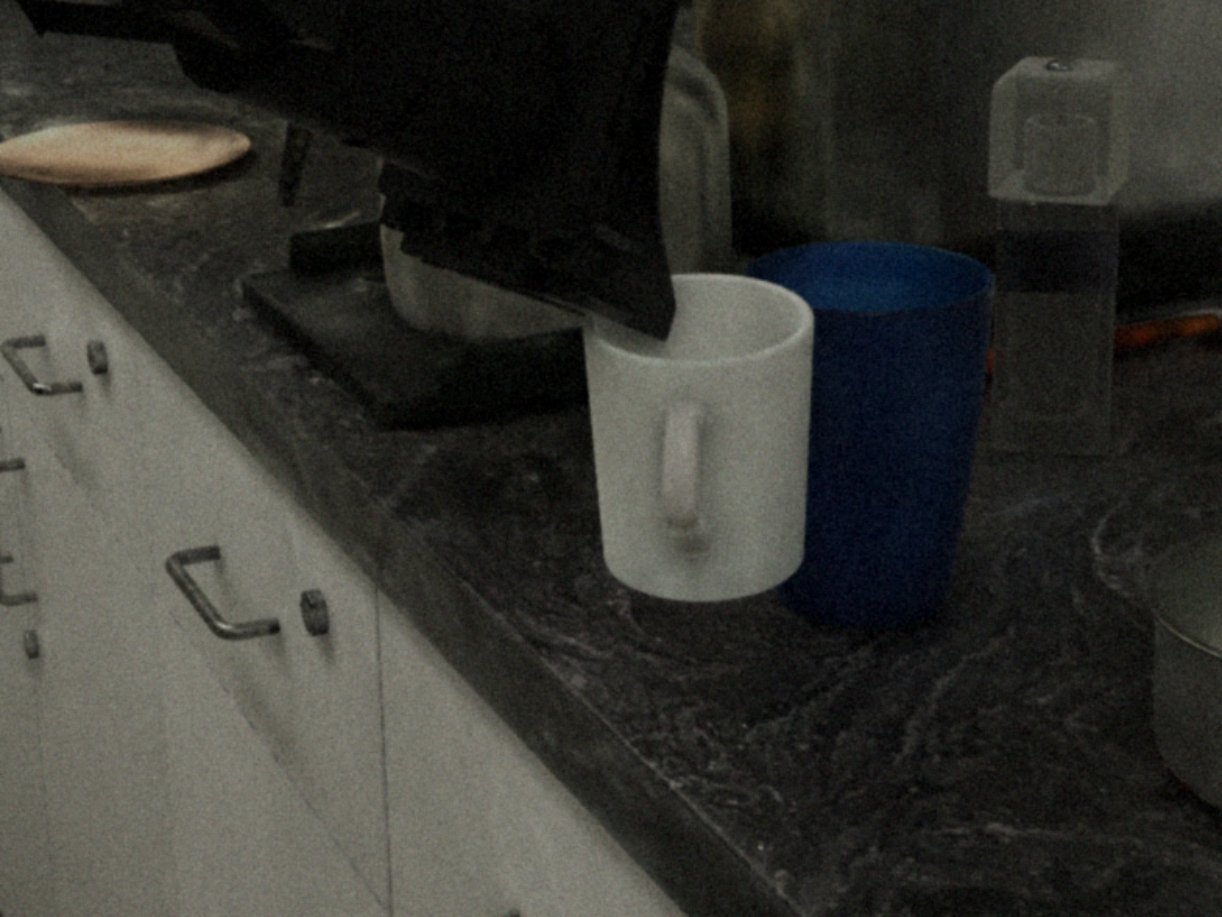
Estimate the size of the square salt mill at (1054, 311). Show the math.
True size ≈ 10.4 cm
Edge pixels: (1050, 453), (1058, 203)
Size in pixels = sqrt((1058 - 1050)^2 + (453 - 203)^2) = 250 px
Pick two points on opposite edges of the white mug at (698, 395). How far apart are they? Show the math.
True size ≈ 10.6 cm
Edge pixels: (698, 274), (698, 601)
Size in pixels = 601 - 274 = 327 px
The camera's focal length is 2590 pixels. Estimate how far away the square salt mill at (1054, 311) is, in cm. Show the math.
Depth = focal length * true size / size in pixels = 2590 * 10.4 / 250 = 107.7 cm
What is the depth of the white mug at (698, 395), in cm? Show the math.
Depth = focal length * true size / size in pixels = 2590 * 10.6 / 327 = 84.0 cm
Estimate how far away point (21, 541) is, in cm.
185.3
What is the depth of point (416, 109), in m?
0.709
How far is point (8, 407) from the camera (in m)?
1.821
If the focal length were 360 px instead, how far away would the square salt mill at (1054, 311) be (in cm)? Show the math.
Depth = focal length * true size / size in pixels = 360 * 10.4 / 250 = 15.0 cm
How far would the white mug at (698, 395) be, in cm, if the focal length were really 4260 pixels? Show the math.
Depth = focal length * true size / size in pixels = 4260 * 10.6 / 327 = 138.1 cm
